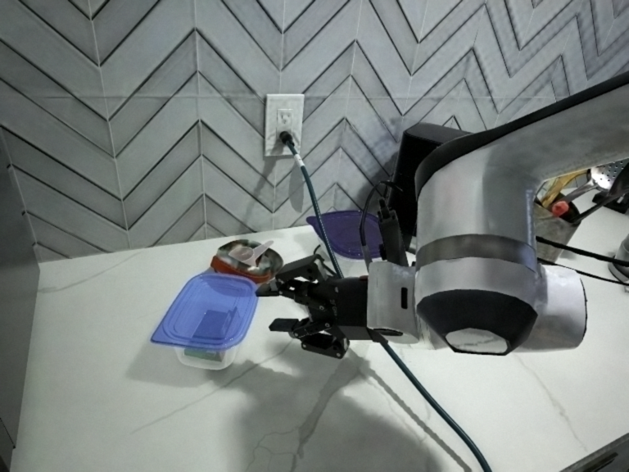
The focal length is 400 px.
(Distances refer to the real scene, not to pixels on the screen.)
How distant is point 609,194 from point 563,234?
129mm

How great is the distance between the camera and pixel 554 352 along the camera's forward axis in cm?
66.5

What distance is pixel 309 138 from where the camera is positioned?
82.9 centimetres

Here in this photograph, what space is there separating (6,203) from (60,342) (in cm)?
21.1

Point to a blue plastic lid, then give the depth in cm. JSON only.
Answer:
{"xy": [188, 311], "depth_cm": 56.6}

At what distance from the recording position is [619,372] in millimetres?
641

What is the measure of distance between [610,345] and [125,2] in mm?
966

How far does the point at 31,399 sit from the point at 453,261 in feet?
1.77

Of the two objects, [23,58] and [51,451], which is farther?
[23,58]

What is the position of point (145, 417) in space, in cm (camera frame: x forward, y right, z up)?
(49.8, -21.2, -22.8)

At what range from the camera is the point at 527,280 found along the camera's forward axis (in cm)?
28.9

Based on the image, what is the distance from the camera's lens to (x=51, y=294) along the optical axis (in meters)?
0.67

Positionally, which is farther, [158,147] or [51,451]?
[158,147]

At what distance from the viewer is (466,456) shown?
496mm

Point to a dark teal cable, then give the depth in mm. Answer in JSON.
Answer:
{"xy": [297, 199], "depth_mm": 822}

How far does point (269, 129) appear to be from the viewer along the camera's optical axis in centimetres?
77.5

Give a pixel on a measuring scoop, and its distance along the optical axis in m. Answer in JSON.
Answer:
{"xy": [246, 256], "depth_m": 0.755}

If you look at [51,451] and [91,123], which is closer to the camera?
[51,451]

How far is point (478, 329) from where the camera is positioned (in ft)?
0.95

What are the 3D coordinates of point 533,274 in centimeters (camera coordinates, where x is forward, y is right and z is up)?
(29.7, 16.4, -2.9)
